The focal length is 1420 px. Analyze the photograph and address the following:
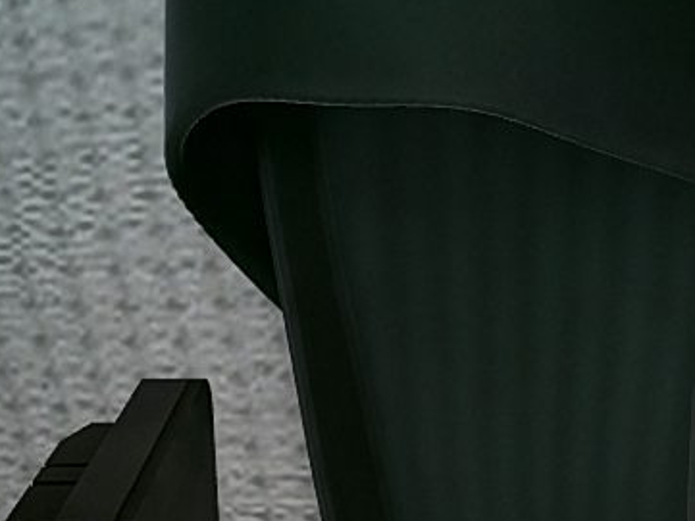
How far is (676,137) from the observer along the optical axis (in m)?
0.194

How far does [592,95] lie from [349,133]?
0.266 ft

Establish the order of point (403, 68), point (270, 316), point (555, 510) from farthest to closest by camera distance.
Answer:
point (270, 316) > point (555, 510) > point (403, 68)

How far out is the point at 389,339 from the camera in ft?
0.901

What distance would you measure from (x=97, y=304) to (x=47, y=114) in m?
0.044

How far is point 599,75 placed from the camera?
0.192 m

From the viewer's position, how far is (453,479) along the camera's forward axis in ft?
0.917

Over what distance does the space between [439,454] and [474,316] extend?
0.030 meters

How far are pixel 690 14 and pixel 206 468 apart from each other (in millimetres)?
95

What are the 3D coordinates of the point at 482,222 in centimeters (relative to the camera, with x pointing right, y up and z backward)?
(2.5, 0.7, -26.3)

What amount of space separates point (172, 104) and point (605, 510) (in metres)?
0.116

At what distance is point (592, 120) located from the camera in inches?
7.54

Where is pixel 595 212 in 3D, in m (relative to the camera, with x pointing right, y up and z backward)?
(0.046, 0.009, -0.259)

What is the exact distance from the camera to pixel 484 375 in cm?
27.2

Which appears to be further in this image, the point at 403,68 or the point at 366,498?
the point at 366,498

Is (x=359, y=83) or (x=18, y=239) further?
(x=18, y=239)

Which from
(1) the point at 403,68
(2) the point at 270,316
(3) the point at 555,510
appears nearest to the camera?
(1) the point at 403,68

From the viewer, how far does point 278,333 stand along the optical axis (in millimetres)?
306

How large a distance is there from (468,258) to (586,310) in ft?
0.079

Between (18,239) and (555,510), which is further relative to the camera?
(18,239)

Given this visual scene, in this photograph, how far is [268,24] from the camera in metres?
0.205

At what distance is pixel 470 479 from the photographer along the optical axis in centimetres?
27.8

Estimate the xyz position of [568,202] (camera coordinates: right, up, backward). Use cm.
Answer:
(4.1, 1.1, -26.0)
